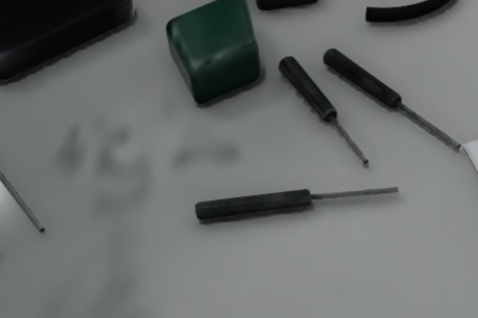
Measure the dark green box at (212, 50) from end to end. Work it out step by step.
True size ≈ 3.8 cm
Edge pixels: (176, 66), (254, 33)
Size in pixels = √((254 - 176)² + (66 - 33)²) = 85 px
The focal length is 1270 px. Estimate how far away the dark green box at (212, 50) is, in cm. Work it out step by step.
Depth = focal length × true size / size in pixels = 1270 × 3.8 / 85 = 56.8 cm
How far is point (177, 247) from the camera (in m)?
0.492
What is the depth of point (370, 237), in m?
0.493
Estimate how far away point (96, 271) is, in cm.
48.4
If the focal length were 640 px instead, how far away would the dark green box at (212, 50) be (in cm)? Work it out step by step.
Depth = focal length × true size / size in pixels = 640 × 3.8 / 85 = 28.6 cm
